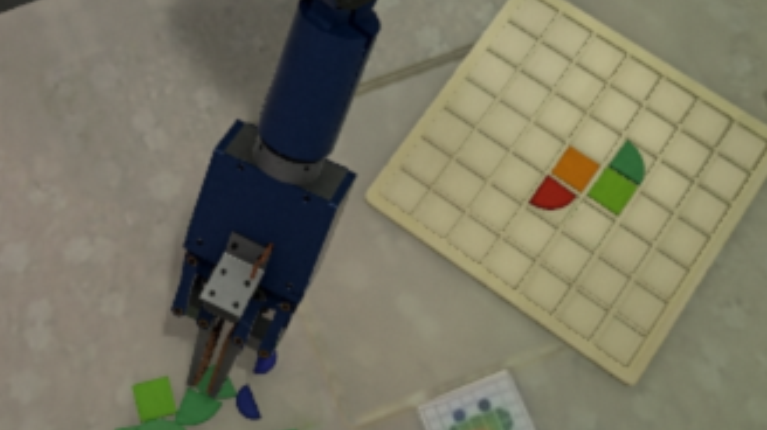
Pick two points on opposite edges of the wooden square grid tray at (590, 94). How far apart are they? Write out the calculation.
True span ≈ 22.3 cm
Edge pixels: (447, 82), (710, 266)
Apparent span = √((710 - 447)² + (266 - 82)²) = 321 px
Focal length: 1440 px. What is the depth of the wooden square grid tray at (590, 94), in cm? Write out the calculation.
Distance = focal length × true span / apparent span = 1440 × 22.3 / 321 = 100.0 cm
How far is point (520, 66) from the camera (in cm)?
107.5
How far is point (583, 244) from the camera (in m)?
1.019
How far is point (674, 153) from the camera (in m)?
1.047
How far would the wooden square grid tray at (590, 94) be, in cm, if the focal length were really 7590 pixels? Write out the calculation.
Distance = focal length × true span / apparent span = 7590 × 22.3 / 321 = 527.3 cm
